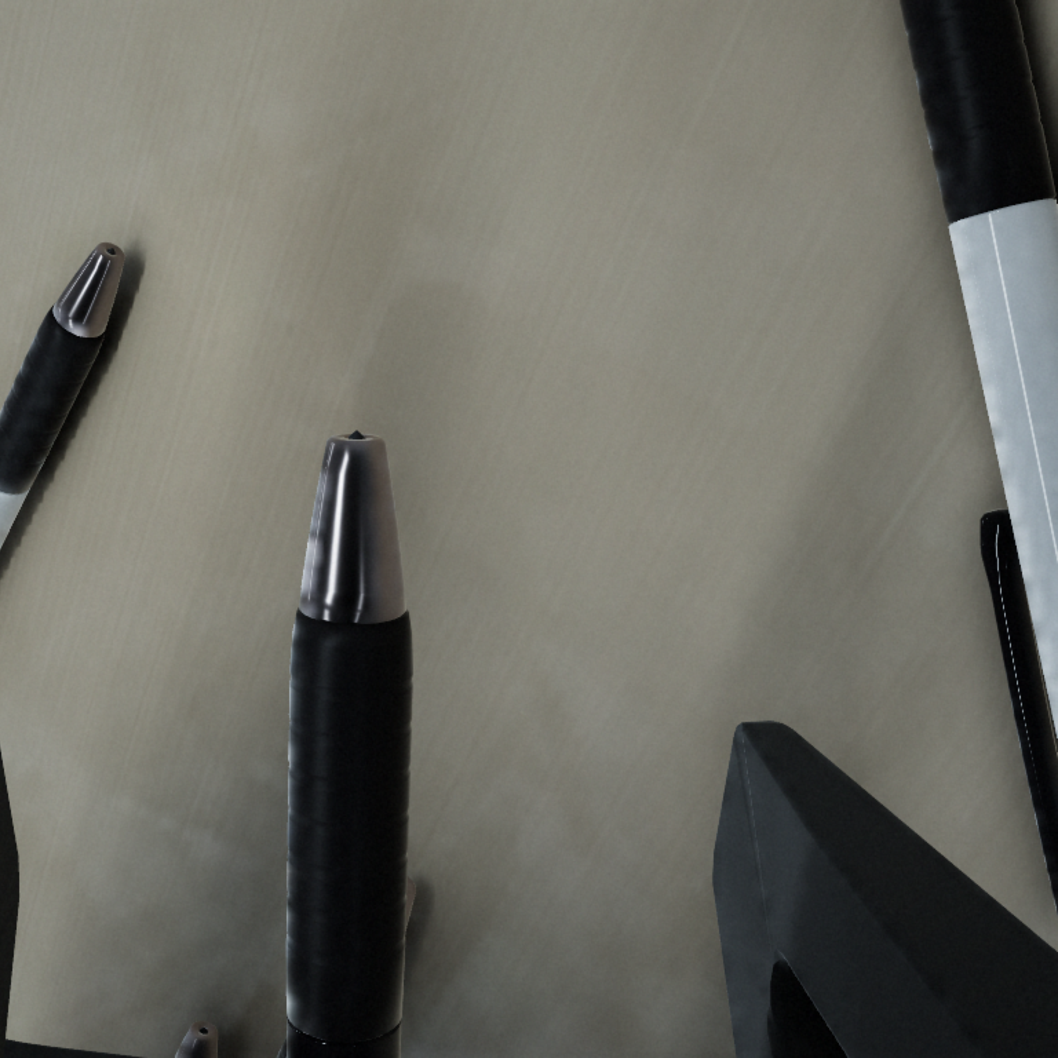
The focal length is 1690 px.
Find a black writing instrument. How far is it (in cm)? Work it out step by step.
Position in the image: (362, 967)
Opposite edges: (288, 832), (408, 834)
Span in pixels = √((408 - 288)² + (834 - 832)²) = 120 px
True span ≈ 1.1 cm
Depth = focal length × true span / span in pixels = 1690 × 1.1 / 120 = 15.5 cm
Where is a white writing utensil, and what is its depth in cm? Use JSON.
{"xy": [35, 426], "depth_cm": 29.5}
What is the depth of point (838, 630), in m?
0.20
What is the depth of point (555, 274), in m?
0.22
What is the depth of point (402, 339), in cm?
24.3
